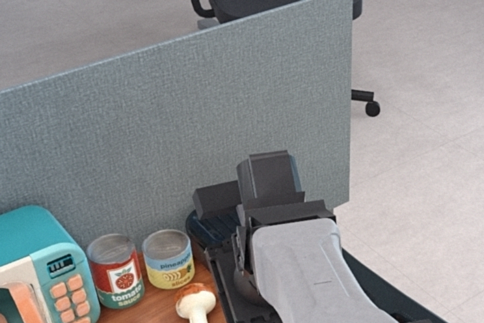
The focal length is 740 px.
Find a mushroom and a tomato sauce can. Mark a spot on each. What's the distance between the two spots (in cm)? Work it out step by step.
Mushroom: pixel (192, 307), depth ≈ 97.5 cm
Tomato sauce can: pixel (116, 280), depth ≈ 98.5 cm
Gap across the image ≈ 10.9 cm
Depth gap = 98.5 − 97.5 = 1.0 cm
Straight-line distance = √(gap across the image² + depth gap²) = √(10.9² + 1.0²) = 10.9 cm
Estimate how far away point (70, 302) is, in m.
0.936
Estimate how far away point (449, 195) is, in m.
2.367
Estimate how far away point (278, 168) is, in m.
0.650
